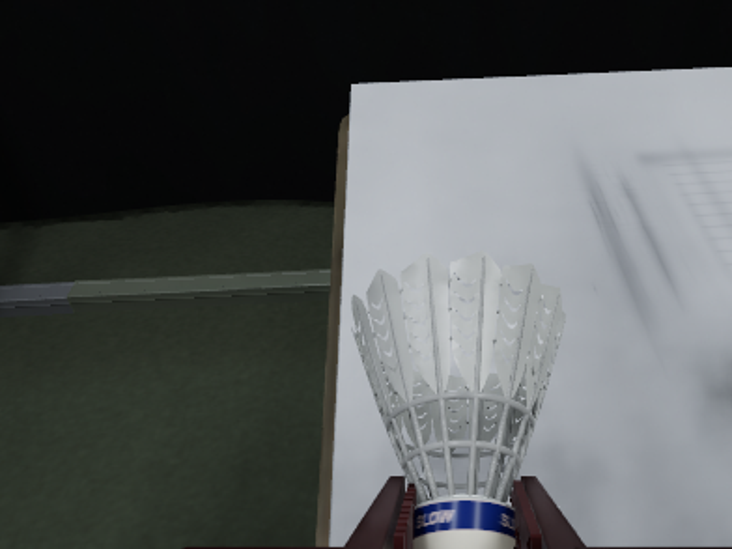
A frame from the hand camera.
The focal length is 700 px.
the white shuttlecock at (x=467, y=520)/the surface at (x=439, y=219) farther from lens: The surface at (x=439, y=219)
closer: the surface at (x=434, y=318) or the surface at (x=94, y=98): The surface at (x=434, y=318)
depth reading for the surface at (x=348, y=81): 146.9 centimeters
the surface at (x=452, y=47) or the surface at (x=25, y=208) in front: The surface at (x=452, y=47)
